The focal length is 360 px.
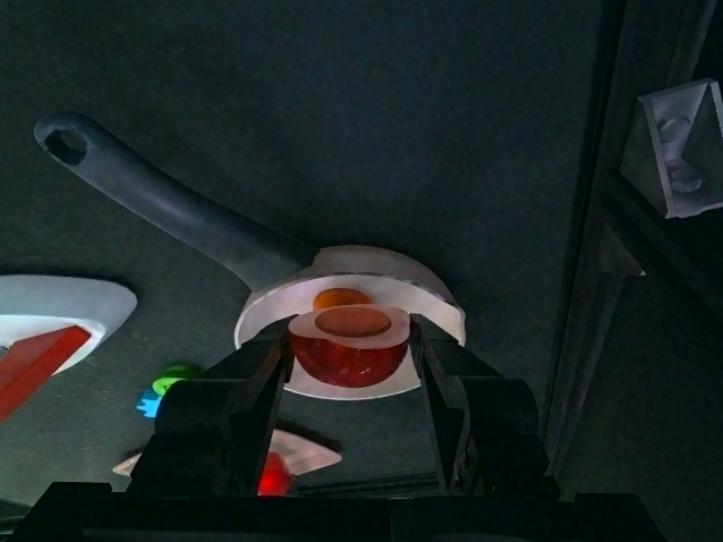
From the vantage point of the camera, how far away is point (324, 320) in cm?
15.6

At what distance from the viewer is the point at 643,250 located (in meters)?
0.118

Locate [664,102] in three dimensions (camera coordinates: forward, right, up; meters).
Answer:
(0.107, 0.090, 0.050)

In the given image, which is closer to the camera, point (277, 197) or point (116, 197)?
point (116, 197)

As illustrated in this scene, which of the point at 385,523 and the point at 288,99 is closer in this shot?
the point at 385,523

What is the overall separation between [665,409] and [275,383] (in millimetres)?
183

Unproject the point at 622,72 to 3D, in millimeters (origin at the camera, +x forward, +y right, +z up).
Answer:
(107, 78, 59)

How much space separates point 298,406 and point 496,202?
23.9cm

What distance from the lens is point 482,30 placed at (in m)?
0.114

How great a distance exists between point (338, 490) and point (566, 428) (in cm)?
31.9

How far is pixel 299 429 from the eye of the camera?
1.139ft

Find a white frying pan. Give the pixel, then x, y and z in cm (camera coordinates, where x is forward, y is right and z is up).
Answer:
[151,193], at (11.0, -6.4, 2.4)

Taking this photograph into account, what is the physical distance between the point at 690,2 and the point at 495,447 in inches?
5.06

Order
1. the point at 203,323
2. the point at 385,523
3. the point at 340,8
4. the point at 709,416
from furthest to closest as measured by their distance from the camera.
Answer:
the point at 203,323 > the point at 709,416 > the point at 340,8 > the point at 385,523

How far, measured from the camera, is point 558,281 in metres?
0.201

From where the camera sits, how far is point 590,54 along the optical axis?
0.392ft

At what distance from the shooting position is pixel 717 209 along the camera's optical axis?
0.345 feet

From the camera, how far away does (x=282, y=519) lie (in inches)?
3.35
